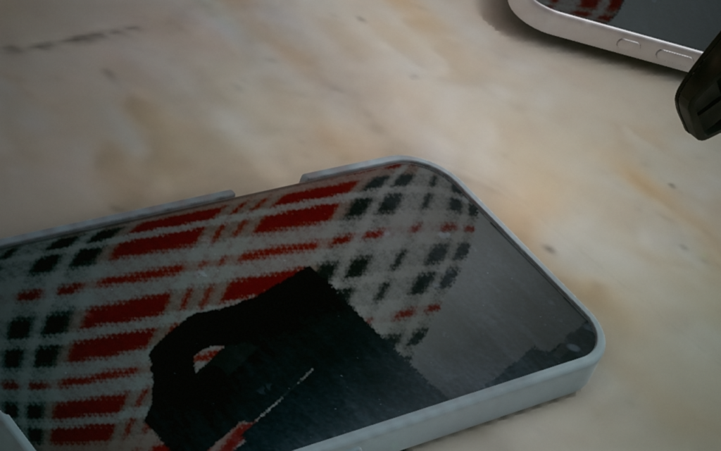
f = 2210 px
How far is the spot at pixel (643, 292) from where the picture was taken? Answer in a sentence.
The z-distance from the camera to the spot at pixel (643, 292) is 53.3 centimetres.
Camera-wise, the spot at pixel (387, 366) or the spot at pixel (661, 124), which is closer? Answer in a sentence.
From the camera's viewpoint, the closer of the spot at pixel (387, 366) and the spot at pixel (661, 124) is the spot at pixel (387, 366).
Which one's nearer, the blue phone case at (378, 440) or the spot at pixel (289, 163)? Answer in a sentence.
For the blue phone case at (378, 440) versus the spot at pixel (289, 163), closer to the camera is the blue phone case at (378, 440).
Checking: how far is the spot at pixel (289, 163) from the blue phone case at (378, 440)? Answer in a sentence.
The direct distance between the spot at pixel (289, 163) and the blue phone case at (378, 440) works out to 10.5 centimetres.
